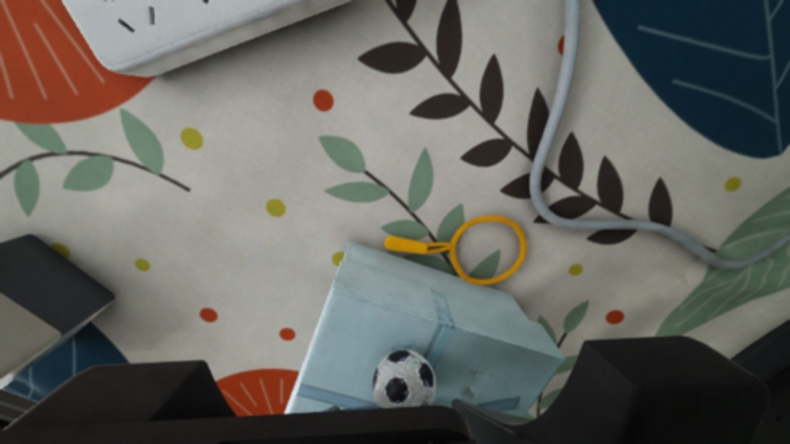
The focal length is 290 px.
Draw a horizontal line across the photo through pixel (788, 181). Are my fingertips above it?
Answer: No
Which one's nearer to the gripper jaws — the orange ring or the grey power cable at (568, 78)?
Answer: The orange ring
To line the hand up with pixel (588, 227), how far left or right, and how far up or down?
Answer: Right: 149 millimetres, then up: 61 millimetres
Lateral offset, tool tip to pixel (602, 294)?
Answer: Right: 183 millimetres
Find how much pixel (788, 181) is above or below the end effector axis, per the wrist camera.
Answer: Up: 94 millimetres
